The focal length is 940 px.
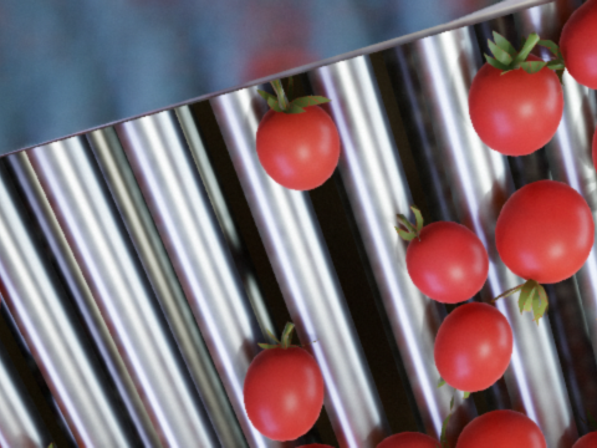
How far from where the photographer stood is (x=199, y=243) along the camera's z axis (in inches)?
11.97

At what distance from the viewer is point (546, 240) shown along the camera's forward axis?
0.861 feet

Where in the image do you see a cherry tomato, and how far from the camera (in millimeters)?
(462, 340), 284 millimeters

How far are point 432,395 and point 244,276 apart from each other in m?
0.102

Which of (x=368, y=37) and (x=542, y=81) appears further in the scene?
(x=542, y=81)

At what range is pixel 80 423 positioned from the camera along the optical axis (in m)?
0.341

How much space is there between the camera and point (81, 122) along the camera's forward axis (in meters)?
0.242

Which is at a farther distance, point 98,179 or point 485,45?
point 485,45

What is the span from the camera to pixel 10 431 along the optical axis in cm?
34.8

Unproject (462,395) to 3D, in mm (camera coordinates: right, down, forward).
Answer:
(55, 58, 317)

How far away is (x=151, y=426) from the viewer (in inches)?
16.56

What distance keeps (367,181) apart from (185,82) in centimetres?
8.0

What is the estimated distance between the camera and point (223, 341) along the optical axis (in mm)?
317

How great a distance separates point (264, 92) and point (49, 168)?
0.077m

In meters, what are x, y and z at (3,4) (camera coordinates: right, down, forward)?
(-0.041, -0.031, 0.133)

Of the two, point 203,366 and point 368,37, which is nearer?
point 368,37

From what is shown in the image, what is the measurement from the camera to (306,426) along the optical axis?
12.08 inches

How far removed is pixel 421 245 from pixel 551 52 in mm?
67
